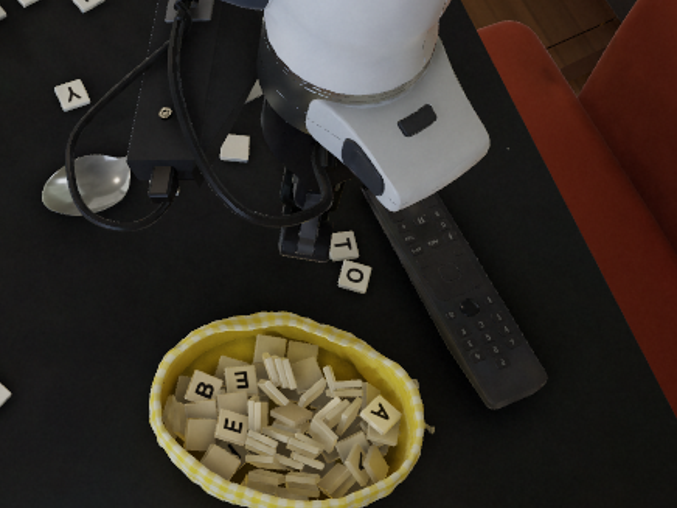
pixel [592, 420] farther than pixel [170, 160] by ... 19.5 cm
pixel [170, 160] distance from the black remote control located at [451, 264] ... 26.3 cm
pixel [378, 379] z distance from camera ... 86.8 cm
